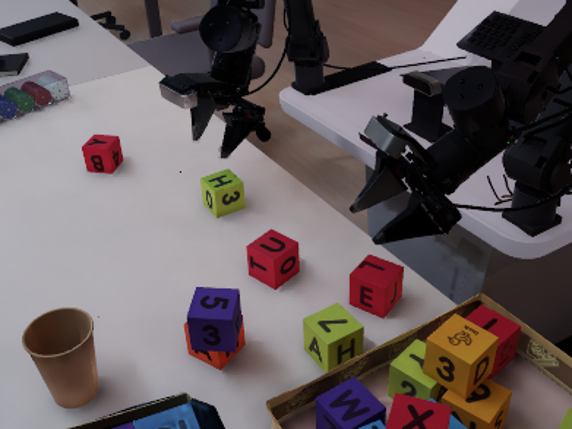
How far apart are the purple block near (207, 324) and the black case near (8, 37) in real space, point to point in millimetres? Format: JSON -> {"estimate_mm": 1374}
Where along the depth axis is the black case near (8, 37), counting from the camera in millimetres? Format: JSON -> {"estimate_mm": 1752}
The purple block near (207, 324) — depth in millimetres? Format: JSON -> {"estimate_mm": 712}
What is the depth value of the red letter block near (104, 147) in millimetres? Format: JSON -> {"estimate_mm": 1141}
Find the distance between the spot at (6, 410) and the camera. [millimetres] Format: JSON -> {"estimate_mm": 734}
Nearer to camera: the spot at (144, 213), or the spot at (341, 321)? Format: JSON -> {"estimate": "spot at (341, 321)"}
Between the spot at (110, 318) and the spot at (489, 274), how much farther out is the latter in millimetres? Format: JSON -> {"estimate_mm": 386}
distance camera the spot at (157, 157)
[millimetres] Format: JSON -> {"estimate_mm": 1209}
